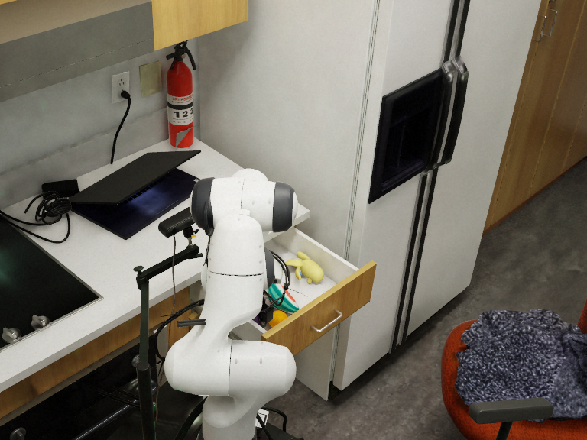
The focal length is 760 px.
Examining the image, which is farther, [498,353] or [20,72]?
[498,353]

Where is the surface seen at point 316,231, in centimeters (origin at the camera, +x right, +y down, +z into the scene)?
(7.7, 3.7, 250.2)

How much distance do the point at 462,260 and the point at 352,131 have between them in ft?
3.715

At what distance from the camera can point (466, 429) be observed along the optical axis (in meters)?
2.257

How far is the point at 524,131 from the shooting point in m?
3.470

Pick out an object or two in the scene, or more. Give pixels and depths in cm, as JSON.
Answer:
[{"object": "yellow toy", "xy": [314, 271], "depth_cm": 231.3}, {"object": "black coiled cable", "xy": [59, 209], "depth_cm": 221.7}, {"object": "freezer door", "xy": [408, 50], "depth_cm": 207.3}, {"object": "red cylinder", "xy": [176, 129], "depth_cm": 256.0}]

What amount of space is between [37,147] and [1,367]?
762 mm

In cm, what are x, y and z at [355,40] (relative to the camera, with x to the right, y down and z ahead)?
(16.8, -48.7, 205.0)

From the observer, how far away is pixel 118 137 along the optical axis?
2.485 metres

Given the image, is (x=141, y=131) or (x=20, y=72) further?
(x=141, y=131)

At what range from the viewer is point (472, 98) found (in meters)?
2.501

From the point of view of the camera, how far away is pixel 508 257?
364.5 centimetres

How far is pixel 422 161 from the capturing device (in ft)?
7.924

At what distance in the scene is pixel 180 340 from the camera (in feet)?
4.850

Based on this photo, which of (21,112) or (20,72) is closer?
(20,72)

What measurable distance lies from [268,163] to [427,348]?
44.64 inches

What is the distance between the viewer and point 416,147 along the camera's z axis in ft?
7.915

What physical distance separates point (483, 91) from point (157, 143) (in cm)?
112.0
